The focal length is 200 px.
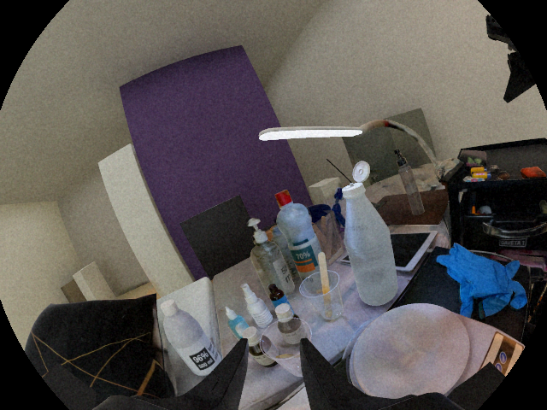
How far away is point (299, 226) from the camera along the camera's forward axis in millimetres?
396

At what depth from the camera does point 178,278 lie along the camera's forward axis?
172.5 centimetres

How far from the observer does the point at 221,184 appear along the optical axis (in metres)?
1.880

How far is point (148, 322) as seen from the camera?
38.2 centimetres

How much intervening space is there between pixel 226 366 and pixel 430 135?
1.914 m

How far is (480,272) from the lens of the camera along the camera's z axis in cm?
18.0

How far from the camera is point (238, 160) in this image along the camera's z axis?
75.51 inches

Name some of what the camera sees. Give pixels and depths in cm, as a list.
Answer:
- small white spray bottle (261, 318): 37.8 cm
- clear pump bottle (263, 256): 45.8 cm
- alcohol bottle (189, 349): 26.4 cm
- blue glove (468, 261): 21.5 cm
- white plastic bottle (361, 227): 27.3 cm

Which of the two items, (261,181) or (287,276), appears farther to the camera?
(261,181)

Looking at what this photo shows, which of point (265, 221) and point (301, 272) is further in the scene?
point (265, 221)

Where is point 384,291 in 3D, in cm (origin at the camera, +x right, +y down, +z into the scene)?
(18.8, 14.8, 28.1)

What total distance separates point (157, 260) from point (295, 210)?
1.790 metres

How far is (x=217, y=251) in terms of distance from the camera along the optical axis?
51.87 inches

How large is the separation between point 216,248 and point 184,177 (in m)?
0.852

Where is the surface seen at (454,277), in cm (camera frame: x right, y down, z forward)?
(30.2, 12.1, 22.0)

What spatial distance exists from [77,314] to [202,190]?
160.6cm

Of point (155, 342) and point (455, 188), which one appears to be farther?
point (155, 342)

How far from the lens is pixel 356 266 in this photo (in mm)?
294
